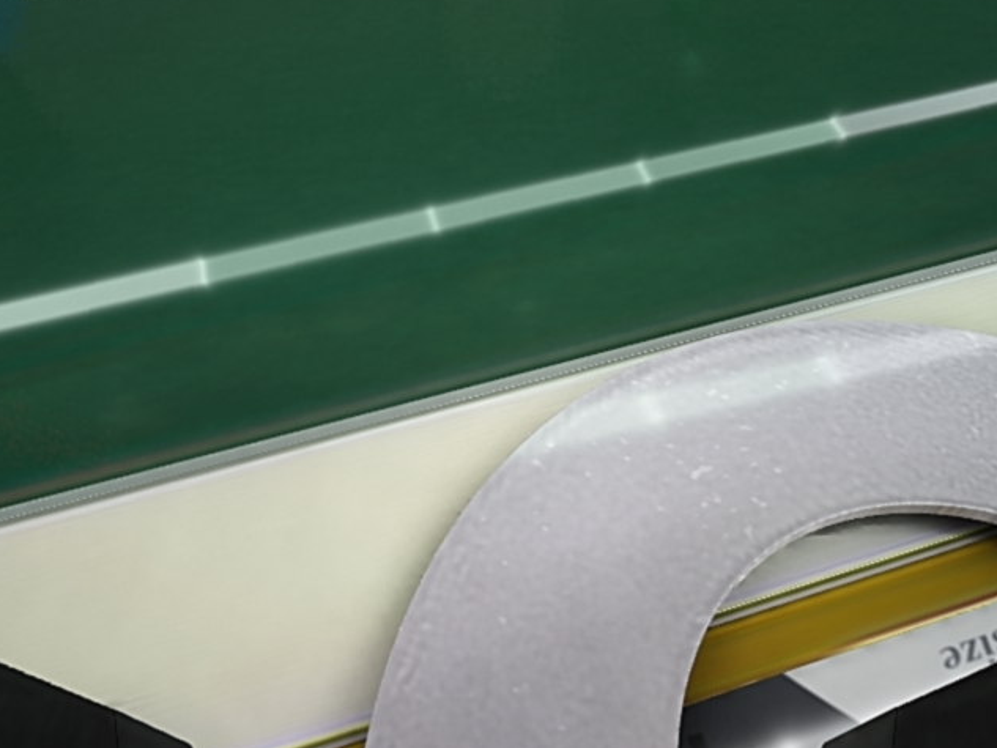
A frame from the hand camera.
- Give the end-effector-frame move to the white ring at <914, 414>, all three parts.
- 8.3 centimetres right, 2.5 centimetres up, 7.3 centimetres forward.
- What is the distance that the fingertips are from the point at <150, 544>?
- Roughly 9.6 centimetres.
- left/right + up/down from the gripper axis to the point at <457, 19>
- 1.8 centimetres left, 13.7 centimetres up.
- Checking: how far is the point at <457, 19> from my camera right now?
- Roughly 23.2 centimetres.
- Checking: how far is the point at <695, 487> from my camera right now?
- Roughly 14.0 centimetres.
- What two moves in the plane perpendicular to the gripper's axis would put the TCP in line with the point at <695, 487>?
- 3.5 centimetres right, 1.2 centimetres up.
